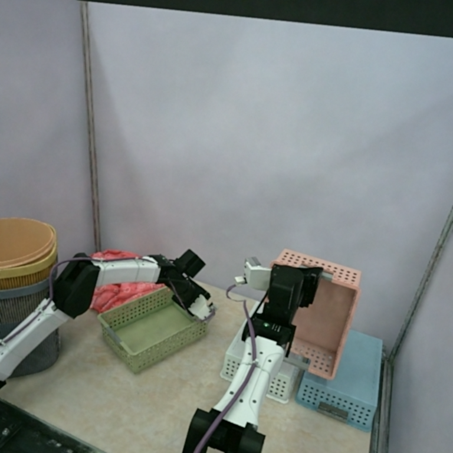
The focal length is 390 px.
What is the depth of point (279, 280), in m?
0.676
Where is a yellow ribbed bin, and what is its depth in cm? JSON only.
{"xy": [42, 265], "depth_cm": 91.8}
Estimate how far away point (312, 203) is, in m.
1.236
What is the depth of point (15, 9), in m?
1.072
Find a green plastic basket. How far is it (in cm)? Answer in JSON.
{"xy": [155, 327], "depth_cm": 126.3}
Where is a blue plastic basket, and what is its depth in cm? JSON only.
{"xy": [350, 378], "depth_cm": 104.6}
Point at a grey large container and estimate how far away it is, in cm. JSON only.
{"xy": [21, 292], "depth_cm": 90.9}
